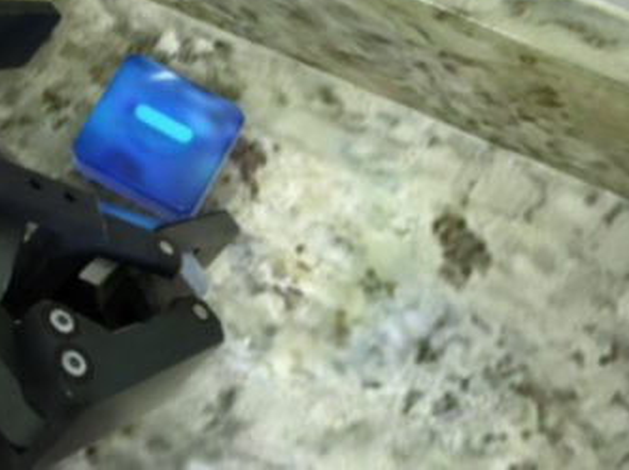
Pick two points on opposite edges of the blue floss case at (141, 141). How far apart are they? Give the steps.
Real size: about 4.2 cm
Edges: (91, 113), (213, 182)
Size in the image = sqrt((213 - 91)^2 + (182 - 113)^2) = 140 px
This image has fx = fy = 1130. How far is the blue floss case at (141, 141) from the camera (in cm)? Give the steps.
Distance from the camera = focal length * real size / size in the image = 1130 * 4.2 / 140 = 33.9 cm
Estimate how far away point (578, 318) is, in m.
0.348
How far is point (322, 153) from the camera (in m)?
0.359
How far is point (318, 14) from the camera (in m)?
0.326
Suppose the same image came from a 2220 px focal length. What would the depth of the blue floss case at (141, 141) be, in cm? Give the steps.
Distance from the camera = focal length * real size / size in the image = 2220 * 4.2 / 140 = 66.6 cm
